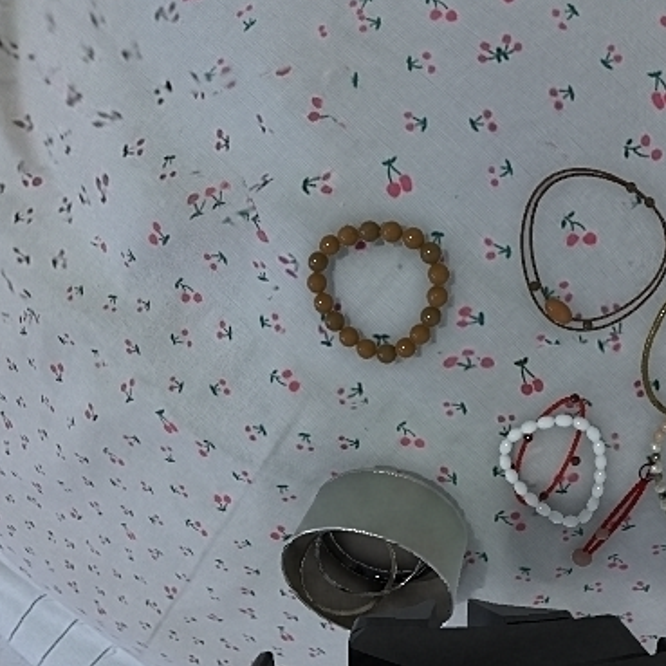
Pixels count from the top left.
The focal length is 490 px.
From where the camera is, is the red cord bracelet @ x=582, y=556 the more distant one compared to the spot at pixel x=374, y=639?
Yes
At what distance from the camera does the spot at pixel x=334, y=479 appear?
28.0cm
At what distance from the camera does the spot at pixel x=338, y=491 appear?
26.1cm
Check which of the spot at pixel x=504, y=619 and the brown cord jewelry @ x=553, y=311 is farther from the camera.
The brown cord jewelry @ x=553, y=311
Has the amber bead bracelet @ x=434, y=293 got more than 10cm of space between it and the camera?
Yes
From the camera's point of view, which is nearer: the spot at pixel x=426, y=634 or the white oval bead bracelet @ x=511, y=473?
The spot at pixel x=426, y=634
